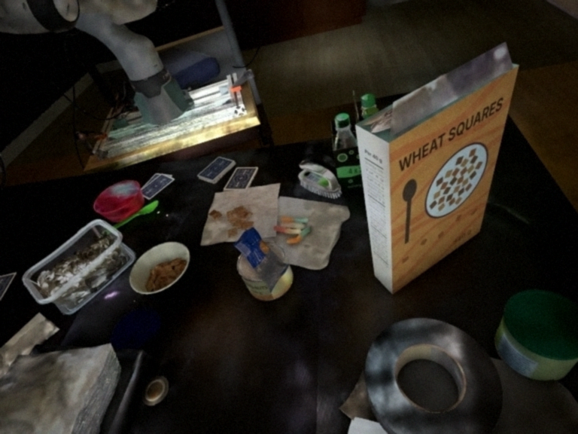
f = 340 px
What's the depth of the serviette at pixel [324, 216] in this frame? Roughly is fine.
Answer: From the viewpoint of this photo, the serviette at pixel [324, 216] is 70 cm away.
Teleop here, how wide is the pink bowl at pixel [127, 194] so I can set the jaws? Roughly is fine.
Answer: To fit around the pink bowl at pixel [127, 194], the fingers should spread 12 cm.
